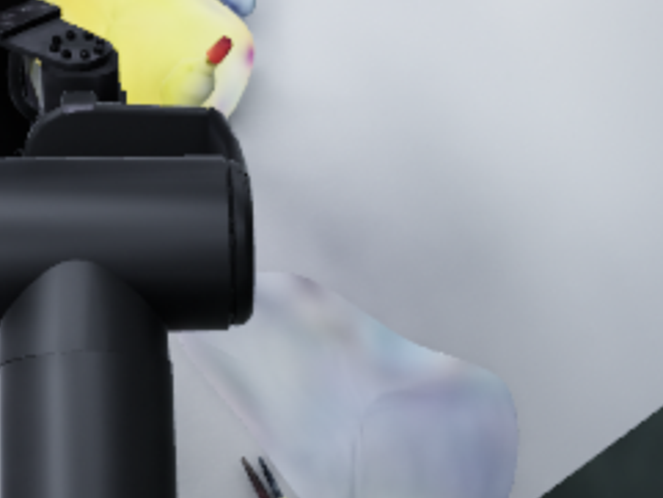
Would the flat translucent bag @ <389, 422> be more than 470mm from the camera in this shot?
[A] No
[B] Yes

[B]

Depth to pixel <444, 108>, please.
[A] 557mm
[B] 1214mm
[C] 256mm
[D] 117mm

[B]

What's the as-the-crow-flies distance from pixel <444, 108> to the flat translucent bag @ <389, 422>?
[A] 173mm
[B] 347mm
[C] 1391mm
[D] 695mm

[B]

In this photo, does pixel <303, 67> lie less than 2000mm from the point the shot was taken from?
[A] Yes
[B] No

[A]

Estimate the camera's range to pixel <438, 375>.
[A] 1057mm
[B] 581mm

[A]

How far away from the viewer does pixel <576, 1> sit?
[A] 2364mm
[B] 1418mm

[B]

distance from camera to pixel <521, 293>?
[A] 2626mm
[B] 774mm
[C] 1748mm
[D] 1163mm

[D]

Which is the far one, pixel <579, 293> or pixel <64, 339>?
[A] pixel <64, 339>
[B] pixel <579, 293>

[B]

